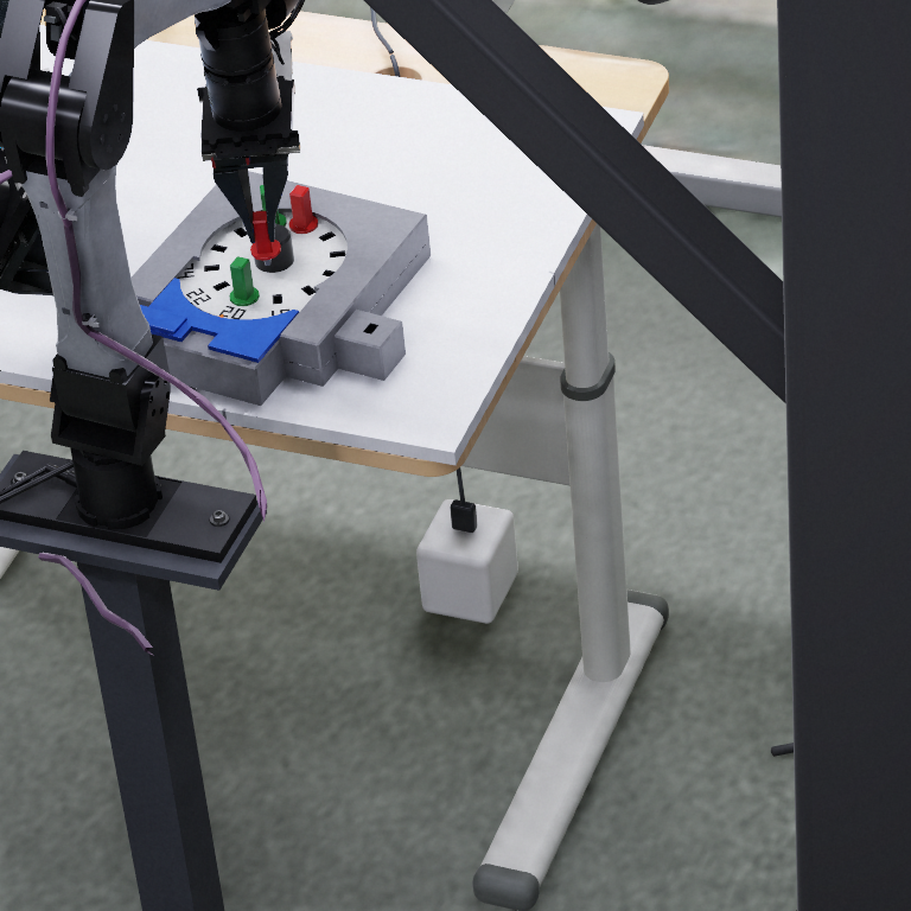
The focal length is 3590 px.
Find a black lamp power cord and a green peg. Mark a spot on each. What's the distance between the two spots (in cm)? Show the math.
Black lamp power cord: pixel (467, 524), depth ≈ 370.6 cm
Green peg: pixel (250, 297), depth ≈ 302.5 cm
Gap across the image ≈ 27.7 cm
Depth gap = 370.6 - 302.5 = 68.1 cm
Total distance = sqrt(gap across the image^2 + depth gap^2) = sqrt(27.7^2 + 68.1^2) = 73.5 cm
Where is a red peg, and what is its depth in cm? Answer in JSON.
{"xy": [261, 247], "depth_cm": 297.4}
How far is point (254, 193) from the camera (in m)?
3.128
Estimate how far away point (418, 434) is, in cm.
293.1
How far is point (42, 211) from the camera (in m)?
2.687
